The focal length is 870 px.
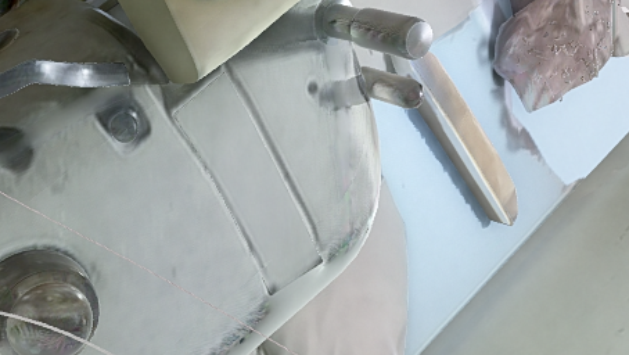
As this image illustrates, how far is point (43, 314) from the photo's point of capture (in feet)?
0.604

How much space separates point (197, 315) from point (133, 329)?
1.9 centimetres

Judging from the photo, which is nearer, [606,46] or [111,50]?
[111,50]

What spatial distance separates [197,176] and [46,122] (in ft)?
0.136

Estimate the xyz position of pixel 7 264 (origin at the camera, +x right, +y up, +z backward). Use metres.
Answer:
(-0.068, -0.019, -0.193)

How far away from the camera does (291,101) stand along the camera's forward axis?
0.777 ft

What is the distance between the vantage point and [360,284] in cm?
53.8

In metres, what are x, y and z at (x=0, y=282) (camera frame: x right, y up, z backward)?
(-0.068, -0.023, -0.189)

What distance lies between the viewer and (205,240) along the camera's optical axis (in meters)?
0.229

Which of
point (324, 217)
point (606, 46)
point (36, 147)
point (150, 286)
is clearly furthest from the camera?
point (606, 46)

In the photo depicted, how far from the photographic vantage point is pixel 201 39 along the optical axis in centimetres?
19.1

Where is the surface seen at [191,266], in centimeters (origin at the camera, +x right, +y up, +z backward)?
(-3.2, -2.3, -22.9)

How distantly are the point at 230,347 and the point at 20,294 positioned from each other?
0.077 meters

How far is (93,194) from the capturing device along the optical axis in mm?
205

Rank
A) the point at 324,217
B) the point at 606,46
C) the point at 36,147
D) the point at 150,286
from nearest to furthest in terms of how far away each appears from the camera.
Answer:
the point at 36,147
the point at 150,286
the point at 324,217
the point at 606,46

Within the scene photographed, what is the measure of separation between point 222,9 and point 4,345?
8.7cm

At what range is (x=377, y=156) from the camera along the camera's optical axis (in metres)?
0.267

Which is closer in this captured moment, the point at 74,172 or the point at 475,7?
the point at 74,172

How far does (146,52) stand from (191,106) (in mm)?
17

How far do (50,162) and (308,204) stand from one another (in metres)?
0.079

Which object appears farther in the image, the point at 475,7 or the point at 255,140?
the point at 475,7

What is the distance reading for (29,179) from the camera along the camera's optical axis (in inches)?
7.69

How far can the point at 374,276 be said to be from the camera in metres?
0.554
